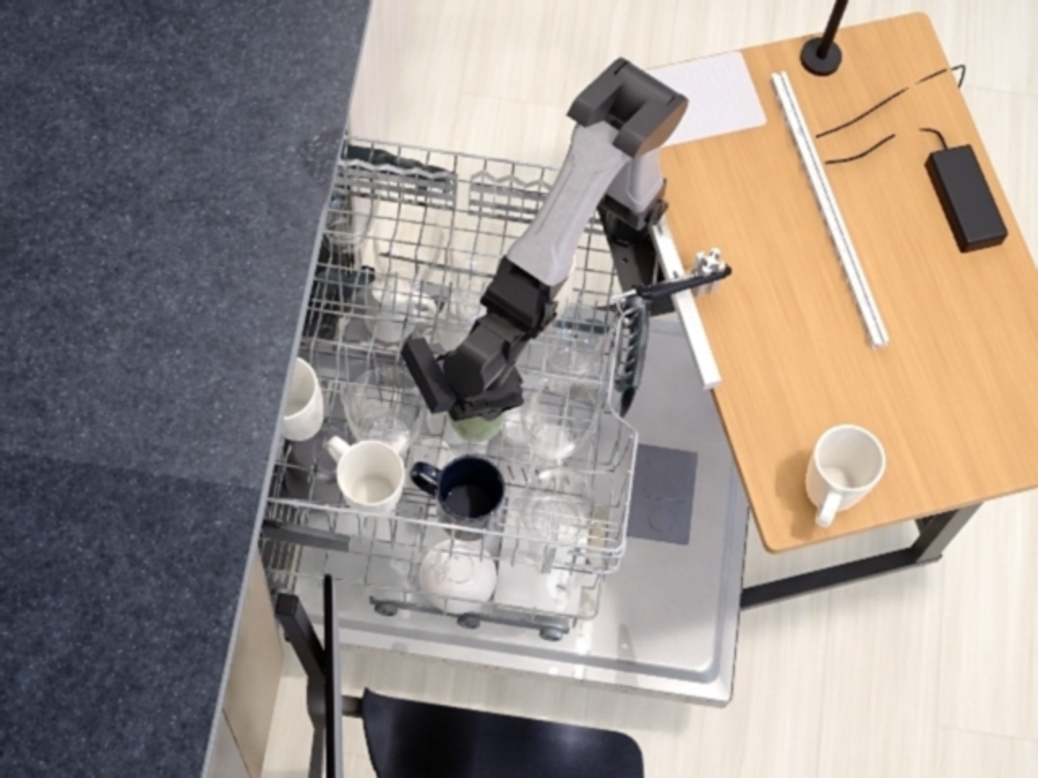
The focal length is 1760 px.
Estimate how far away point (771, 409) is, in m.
2.167
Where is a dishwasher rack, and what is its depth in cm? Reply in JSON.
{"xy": [321, 359], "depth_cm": 239.2}
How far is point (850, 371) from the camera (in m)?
2.191
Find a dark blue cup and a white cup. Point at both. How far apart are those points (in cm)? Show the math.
Dark blue cup: pixel (463, 504), depth ~ 225.4 cm
White cup: pixel (837, 470), depth ~ 212.9 cm
Offset across the image ~ 46.0 cm
Depth offset = 225.4 - 212.9 = 12.5 cm
Straight-line distance = sqrt(offset across the image**2 + depth offset**2) = sqrt(46.0**2 + 12.5**2) = 47.7 cm
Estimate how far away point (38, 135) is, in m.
2.141
